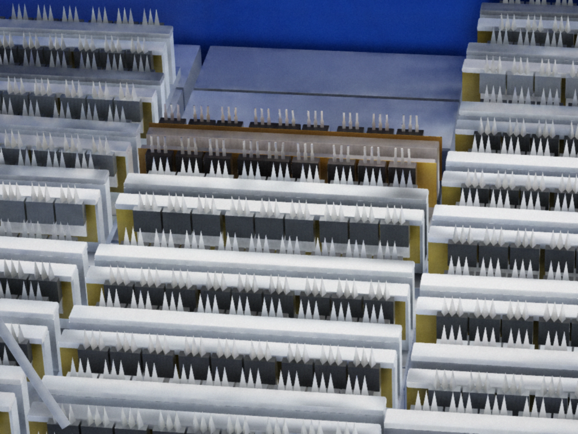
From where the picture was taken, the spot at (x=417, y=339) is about thirty-one inches away.
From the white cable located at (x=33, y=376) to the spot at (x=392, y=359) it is five inches.
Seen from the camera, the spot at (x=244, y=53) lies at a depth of forty inches.
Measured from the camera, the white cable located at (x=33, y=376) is twenty-eight inches away.
